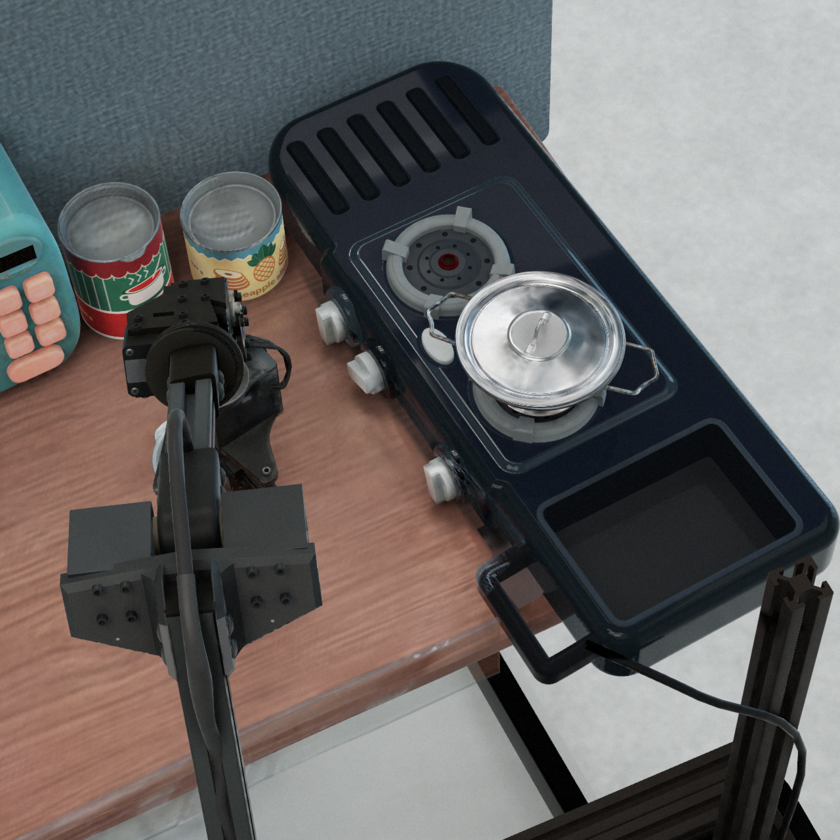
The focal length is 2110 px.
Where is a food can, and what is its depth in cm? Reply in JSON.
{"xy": [114, 275], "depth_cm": 132.7}
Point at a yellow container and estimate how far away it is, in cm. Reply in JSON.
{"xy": [231, 204], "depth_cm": 138.4}
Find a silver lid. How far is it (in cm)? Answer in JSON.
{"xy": [570, 331], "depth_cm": 125.7}
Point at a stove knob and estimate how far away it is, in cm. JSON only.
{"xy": [337, 333], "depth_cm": 135.5}
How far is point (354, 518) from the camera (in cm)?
130.2
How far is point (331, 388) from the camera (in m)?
1.357
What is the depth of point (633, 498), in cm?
129.1
